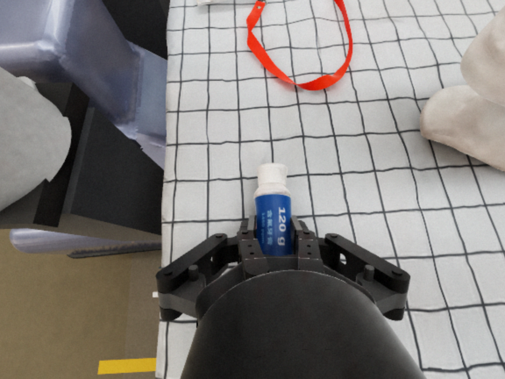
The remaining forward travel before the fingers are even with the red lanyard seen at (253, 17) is 181mm.
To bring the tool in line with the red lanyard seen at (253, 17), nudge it left.
